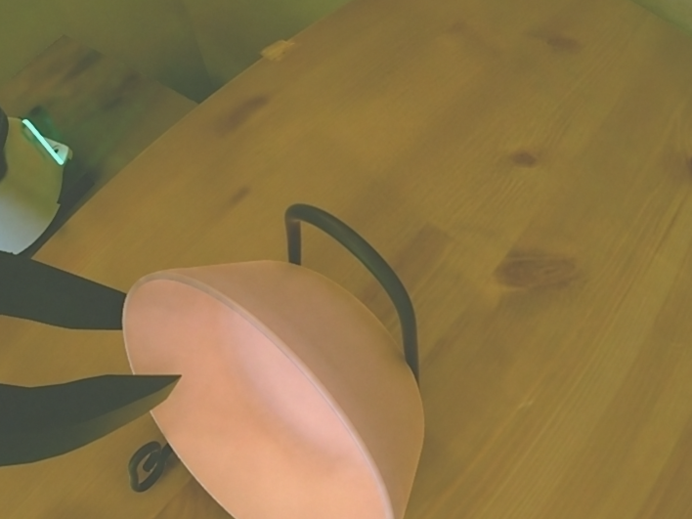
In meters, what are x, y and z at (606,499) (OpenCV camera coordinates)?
(0.131, 0.116, 0.198)

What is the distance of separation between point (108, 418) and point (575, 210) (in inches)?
10.56

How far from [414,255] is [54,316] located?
0.181 m

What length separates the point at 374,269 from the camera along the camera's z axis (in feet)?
0.376

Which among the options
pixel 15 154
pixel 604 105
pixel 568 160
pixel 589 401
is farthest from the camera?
pixel 15 154

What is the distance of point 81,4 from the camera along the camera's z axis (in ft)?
2.466

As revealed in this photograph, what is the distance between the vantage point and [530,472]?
20.8 cm

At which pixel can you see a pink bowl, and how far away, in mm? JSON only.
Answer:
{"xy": [264, 427], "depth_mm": 216}

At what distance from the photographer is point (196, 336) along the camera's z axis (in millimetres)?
201

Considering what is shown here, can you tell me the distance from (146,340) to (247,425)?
6.4cm

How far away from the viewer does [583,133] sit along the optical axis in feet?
0.999

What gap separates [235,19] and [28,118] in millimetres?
475

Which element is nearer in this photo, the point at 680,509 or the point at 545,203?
the point at 680,509

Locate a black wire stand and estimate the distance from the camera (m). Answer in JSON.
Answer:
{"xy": [345, 233], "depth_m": 0.115}

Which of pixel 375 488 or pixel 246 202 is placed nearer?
pixel 375 488

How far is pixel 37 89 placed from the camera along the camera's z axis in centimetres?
61.2

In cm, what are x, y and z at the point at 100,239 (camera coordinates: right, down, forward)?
(-15.4, -1.5, 28.0)

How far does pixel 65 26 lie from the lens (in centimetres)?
75.5

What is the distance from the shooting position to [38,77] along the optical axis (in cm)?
62.7
